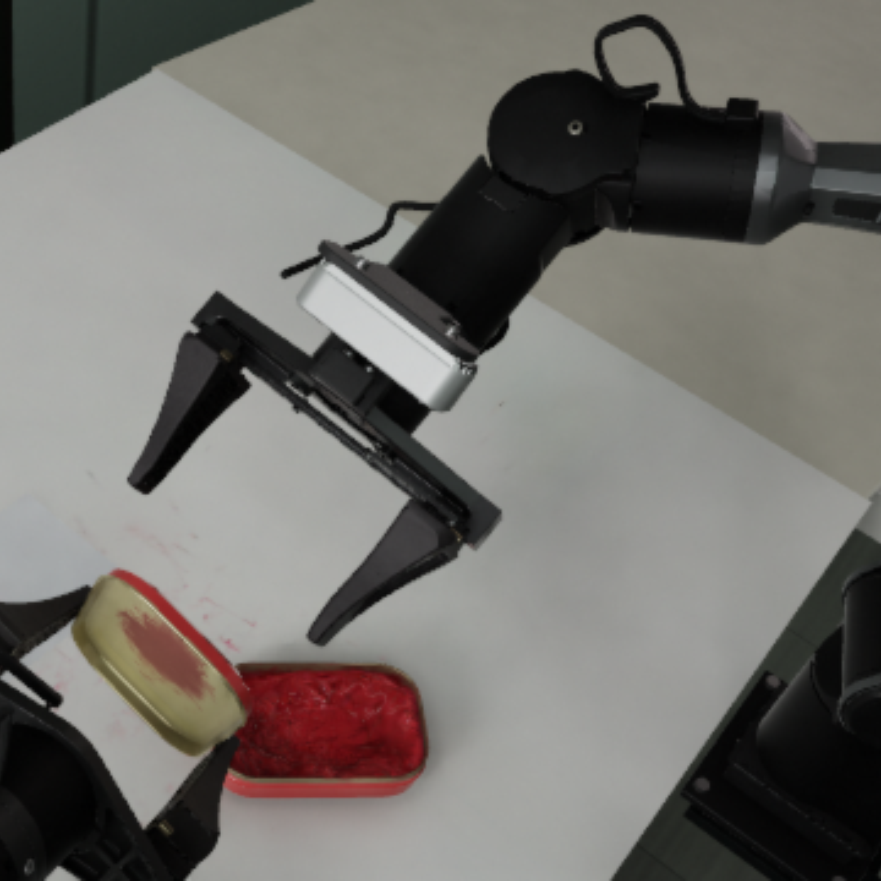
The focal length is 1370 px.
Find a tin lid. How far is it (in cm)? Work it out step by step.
Pixel: (204, 688)
Opposite edges: (89, 592), (232, 735)
Apparent size = √((232 − 89)² + (735 − 592)²) = 202 px
Real size ≈ 8.7 cm
Distance from the camera = focal length × real size ÷ apparent size = 1370 × 8.7 ÷ 202 = 59.0 cm
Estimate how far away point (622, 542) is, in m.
0.992
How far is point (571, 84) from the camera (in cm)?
59.1
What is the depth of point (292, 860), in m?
0.798
